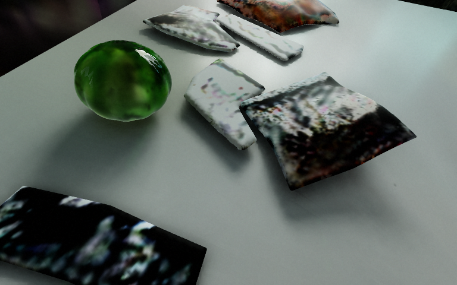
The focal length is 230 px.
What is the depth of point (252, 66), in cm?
26.6
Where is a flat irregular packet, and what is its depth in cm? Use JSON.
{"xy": [187, 16], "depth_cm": 30.6}
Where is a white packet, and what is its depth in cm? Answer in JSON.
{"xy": [220, 76], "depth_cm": 22.6}
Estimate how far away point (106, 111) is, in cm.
15.4
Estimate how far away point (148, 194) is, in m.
0.141
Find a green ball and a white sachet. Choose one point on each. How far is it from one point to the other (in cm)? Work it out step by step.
Green ball: pixel (103, 70), depth ≈ 14.4 cm
White sachet: pixel (261, 38), depth ≈ 31.0 cm
Offset in the image plane ≈ 15.4 cm
Depth offset = 31.0 - 14.4 = 16.6 cm
Total distance = sqrt(offset in the image plane^2 + depth offset^2) = sqrt(15.4^2 + 16.6^2) = 22.6 cm
